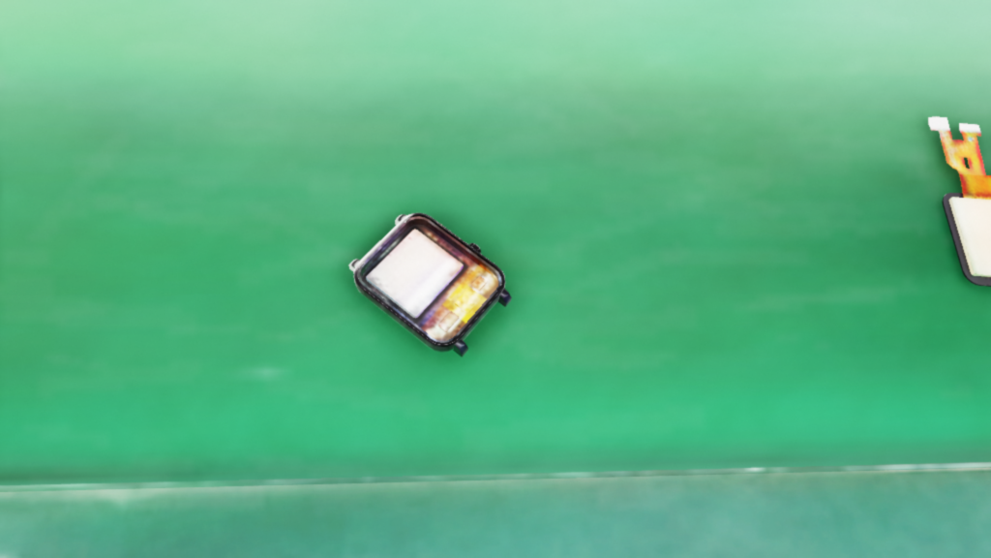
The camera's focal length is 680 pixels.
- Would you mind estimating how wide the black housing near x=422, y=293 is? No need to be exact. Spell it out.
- Five centimetres
